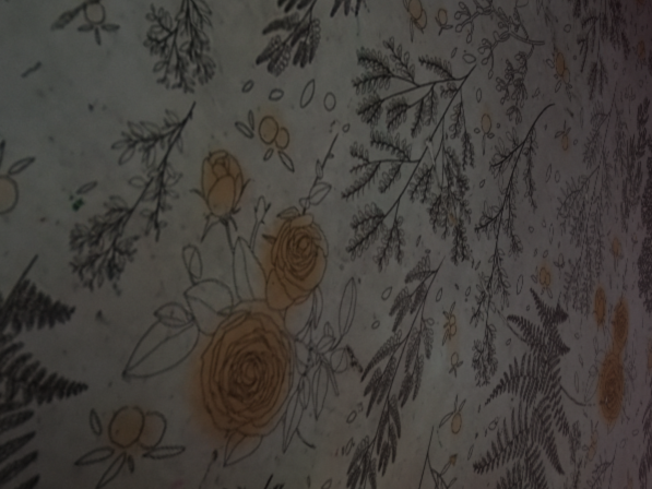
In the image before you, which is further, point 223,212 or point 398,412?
point 398,412

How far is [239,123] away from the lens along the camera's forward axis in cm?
21.9

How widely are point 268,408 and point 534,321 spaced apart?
0.629ft

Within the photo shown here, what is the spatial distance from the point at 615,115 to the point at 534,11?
124 millimetres

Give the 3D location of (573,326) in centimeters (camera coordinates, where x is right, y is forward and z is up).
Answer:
(14.0, 41.1, -4.7)

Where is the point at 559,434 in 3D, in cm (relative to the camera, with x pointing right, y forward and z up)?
(12.7, 39.6, -10.4)

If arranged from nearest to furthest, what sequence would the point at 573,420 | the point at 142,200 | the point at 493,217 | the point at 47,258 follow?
the point at 47,258 < the point at 142,200 < the point at 493,217 < the point at 573,420

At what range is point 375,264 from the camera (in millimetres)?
270

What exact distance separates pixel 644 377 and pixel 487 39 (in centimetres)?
29.2

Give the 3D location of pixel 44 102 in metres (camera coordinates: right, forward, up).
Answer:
(-0.066, 0.172, 0.034)

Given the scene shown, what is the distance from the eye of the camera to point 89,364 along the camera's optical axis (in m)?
0.180

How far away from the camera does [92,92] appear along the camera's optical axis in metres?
0.181

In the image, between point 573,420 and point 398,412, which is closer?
point 398,412

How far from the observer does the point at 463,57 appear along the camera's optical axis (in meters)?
0.320

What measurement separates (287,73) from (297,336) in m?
0.085

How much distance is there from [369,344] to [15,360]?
13.3 centimetres

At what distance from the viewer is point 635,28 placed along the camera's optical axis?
1.618 ft

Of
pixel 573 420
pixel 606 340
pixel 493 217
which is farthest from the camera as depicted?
pixel 606 340

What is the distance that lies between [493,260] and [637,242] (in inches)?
8.08

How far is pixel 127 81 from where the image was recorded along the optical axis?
18.9cm

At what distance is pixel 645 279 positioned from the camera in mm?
509

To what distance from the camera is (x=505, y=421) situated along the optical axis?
34.8cm
